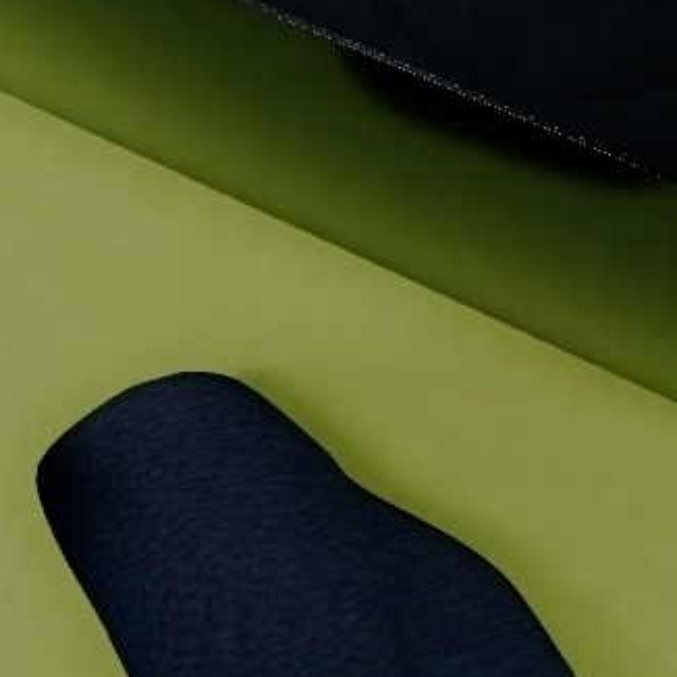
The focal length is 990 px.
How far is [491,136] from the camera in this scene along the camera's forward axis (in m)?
0.16

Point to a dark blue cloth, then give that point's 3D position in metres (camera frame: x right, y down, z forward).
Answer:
(252, 634), at (-0.014, 0.047, 0.161)

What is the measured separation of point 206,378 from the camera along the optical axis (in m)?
0.18

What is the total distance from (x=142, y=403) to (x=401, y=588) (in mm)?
56

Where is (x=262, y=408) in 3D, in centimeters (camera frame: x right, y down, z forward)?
(-1.4, 1.3, 18.6)

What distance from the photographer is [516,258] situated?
190mm

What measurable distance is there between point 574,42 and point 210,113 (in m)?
0.07

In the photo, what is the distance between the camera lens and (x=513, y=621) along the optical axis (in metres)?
0.17

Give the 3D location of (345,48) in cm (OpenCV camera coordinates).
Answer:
(0.1, -4.6, 15.4)

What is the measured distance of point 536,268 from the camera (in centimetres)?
19.0

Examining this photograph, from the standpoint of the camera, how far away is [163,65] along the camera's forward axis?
188 millimetres

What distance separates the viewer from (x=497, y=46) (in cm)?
16.4

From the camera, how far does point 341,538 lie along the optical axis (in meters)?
0.17

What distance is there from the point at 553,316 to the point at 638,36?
62 mm
